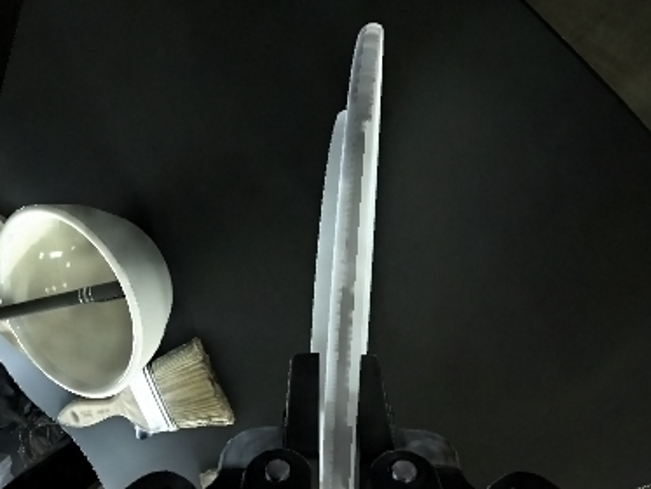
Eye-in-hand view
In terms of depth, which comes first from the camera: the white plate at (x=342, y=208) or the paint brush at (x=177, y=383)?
white plate
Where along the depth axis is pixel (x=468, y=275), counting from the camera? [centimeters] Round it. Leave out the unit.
28
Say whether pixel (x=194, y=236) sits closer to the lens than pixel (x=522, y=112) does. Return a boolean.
false
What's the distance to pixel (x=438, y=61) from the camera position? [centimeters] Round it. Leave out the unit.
25
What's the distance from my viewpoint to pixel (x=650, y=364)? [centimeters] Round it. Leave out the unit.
25
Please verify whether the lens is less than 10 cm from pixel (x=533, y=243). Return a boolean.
false
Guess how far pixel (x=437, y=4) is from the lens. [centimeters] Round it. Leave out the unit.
24
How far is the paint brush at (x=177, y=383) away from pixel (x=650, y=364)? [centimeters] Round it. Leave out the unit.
30
